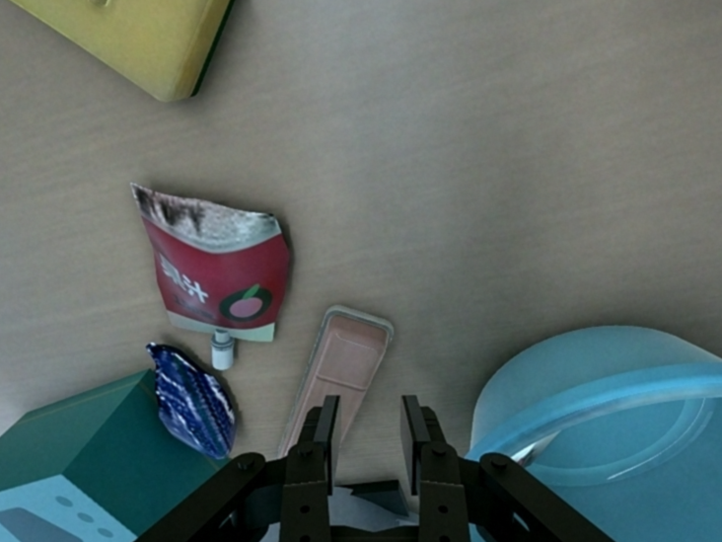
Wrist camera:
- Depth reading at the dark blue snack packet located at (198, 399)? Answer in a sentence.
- The range from the camera to the dark blue snack packet located at (198, 399) is 11.0 inches.
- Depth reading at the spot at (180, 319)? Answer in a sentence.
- The range from the camera to the spot at (180, 319) is 10.3 inches.
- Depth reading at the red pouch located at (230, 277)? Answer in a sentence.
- The range from the camera to the red pouch located at (230, 277) is 8.7 inches.
